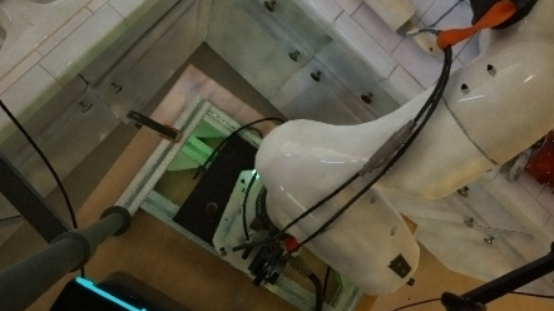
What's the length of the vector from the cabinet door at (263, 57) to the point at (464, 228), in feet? around 2.5 ft
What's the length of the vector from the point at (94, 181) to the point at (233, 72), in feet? around 2.1 ft
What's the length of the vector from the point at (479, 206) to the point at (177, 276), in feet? around 2.4 ft
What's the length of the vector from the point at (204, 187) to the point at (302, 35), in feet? around 1.4 ft
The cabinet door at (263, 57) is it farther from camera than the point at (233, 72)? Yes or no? no
